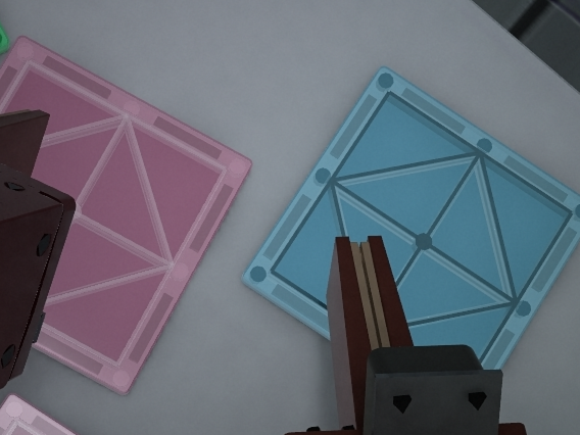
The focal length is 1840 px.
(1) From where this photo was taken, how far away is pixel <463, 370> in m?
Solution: 0.389 meters
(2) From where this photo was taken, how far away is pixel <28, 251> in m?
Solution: 0.367 meters
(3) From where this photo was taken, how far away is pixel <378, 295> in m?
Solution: 0.456 meters
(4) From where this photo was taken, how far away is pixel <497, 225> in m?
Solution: 0.520 meters
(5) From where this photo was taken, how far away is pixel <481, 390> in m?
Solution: 0.385 meters
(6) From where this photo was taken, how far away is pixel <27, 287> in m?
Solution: 0.374 meters
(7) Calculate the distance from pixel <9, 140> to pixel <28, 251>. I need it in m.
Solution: 0.091 meters
